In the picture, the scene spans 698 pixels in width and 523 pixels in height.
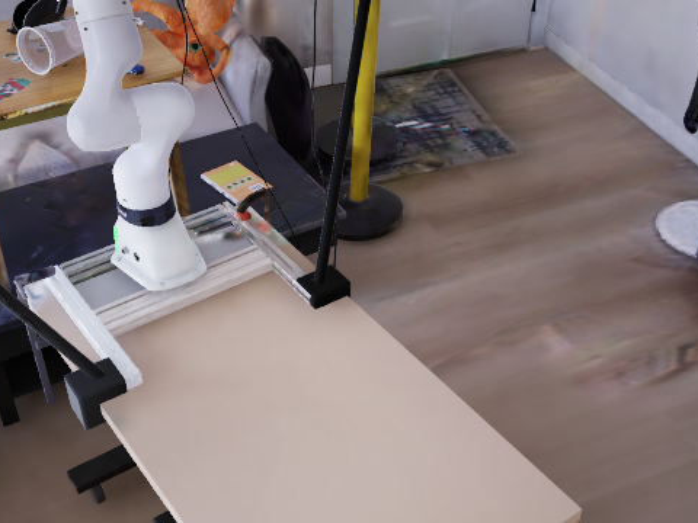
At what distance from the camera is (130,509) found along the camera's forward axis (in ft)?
8.213

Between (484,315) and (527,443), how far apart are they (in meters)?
0.542

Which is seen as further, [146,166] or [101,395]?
[146,166]

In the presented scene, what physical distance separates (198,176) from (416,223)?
0.880 metres

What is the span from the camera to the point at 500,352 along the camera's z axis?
2970 mm

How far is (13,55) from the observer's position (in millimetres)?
2457

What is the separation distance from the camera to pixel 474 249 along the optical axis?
11.098ft

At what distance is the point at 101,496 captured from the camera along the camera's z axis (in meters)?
2.484

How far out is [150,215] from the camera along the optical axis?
2043 millimetres

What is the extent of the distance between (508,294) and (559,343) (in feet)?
0.892

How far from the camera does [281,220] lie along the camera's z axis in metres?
2.821

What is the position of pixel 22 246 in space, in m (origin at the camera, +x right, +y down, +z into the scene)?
(-0.908, -0.043, 2.718)

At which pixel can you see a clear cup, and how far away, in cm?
[38, 54], 241.9 cm

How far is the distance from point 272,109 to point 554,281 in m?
1.328

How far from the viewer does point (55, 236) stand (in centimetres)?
275.6

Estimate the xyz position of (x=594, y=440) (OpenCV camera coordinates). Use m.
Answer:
(0.688, 0.504, 2.688)

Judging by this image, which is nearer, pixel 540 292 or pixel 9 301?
pixel 9 301
